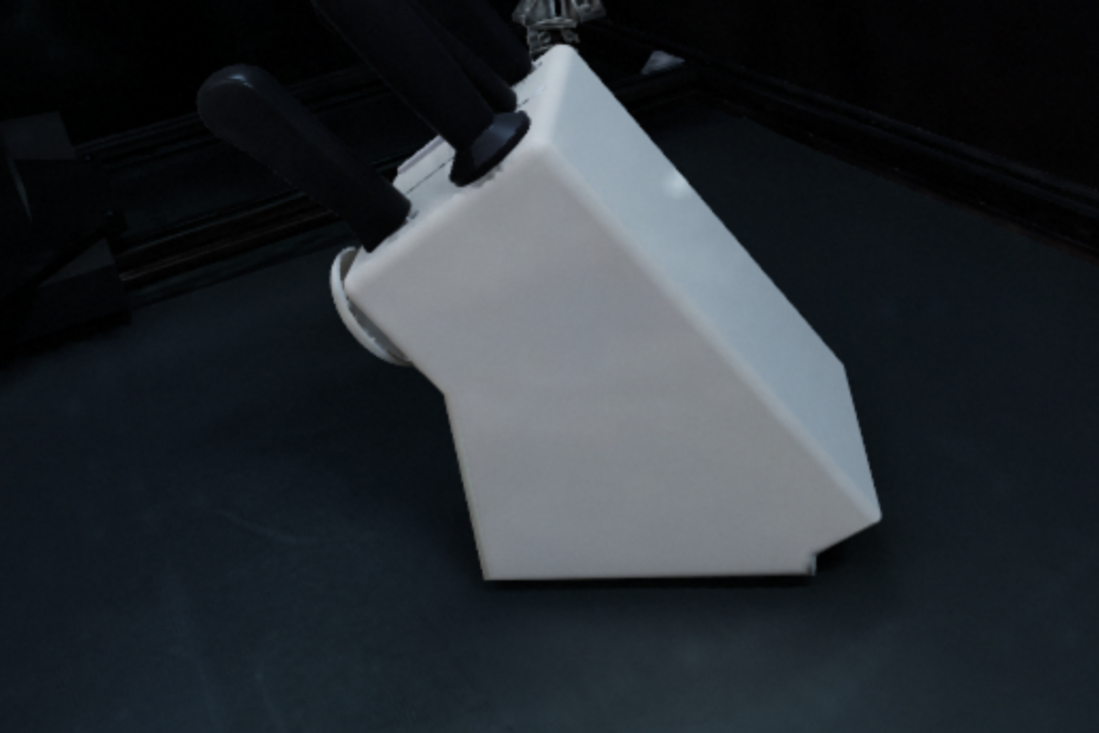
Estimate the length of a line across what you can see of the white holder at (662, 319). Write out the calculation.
True span ≈ 14.1 cm
Edges: (411, 167), (750, 575)
Apparent span = √((750 - 411)² + (575 - 167)²) = 530 px
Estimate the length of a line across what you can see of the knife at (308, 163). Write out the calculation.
True span ≈ 5.4 cm
Edges: (211, 76), (388, 235)
Apparent span = √((388 - 211)² + (235 - 76)²) = 238 px
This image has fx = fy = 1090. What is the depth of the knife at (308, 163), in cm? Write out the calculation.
Distance = focal length · true span / apparent span = 1090 · 5.4 / 238 = 24.7 cm
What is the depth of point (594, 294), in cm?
25.7
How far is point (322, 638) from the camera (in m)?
0.305
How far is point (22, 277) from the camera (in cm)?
45.4
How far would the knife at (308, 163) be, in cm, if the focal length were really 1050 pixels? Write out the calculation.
Distance = focal length · true span / apparent span = 1050 · 5.4 / 238 = 23.8 cm
